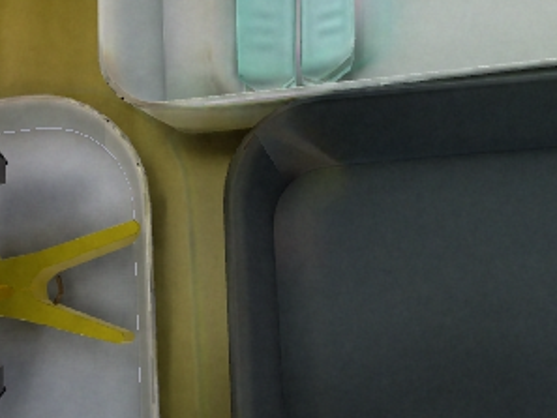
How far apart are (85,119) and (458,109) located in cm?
10.6

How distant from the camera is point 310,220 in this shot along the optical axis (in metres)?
0.18

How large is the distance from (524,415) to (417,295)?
40 millimetres

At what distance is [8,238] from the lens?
191 millimetres

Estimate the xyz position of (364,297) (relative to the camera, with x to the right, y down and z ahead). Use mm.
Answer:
(24, 24, 179)

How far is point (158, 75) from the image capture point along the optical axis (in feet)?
0.63

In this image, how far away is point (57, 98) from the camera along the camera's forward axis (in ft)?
0.61

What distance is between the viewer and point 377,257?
0.18 m

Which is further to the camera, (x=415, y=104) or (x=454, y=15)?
(x=454, y=15)

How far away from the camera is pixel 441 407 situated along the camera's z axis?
17.1cm

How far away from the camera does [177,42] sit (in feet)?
0.65

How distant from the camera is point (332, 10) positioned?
0.18m

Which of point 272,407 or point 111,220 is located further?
point 111,220

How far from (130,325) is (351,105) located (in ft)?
0.29

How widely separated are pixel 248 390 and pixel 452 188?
0.08 m

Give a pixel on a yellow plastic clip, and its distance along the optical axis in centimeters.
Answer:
(19, 285), 17.8 centimeters

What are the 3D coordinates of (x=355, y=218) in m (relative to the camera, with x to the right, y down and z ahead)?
(0.022, 0.003, 0.183)
